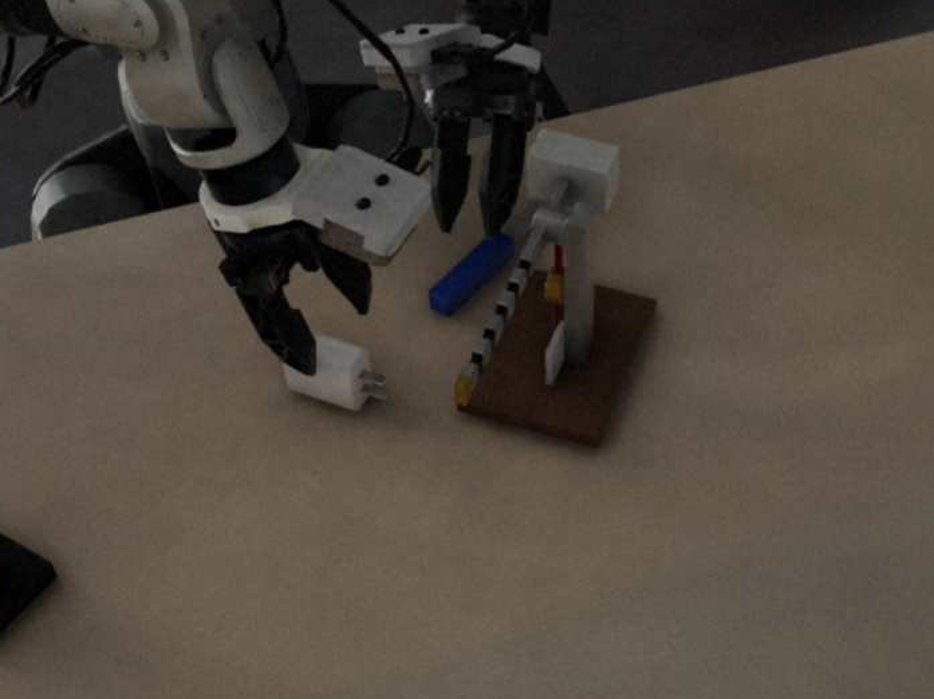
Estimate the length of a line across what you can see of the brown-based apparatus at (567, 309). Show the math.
Physical span: about 17.5 cm
Opposite edges: (529, 429), (619, 146)
Span in the image = sqrt((619 - 529)^2 + (429 - 146)^2) = 297 px
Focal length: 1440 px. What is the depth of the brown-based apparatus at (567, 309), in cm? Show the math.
Distance from the camera = focal length * physical span / span in the image = 1440 * 17.5 / 297 = 84.8 cm
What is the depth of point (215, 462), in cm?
83.6
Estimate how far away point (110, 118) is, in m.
2.192
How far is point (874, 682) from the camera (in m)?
0.772
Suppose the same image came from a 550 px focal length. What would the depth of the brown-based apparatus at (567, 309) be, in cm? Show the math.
Distance from the camera = focal length * physical span / span in the image = 550 * 17.5 / 297 = 32.4 cm
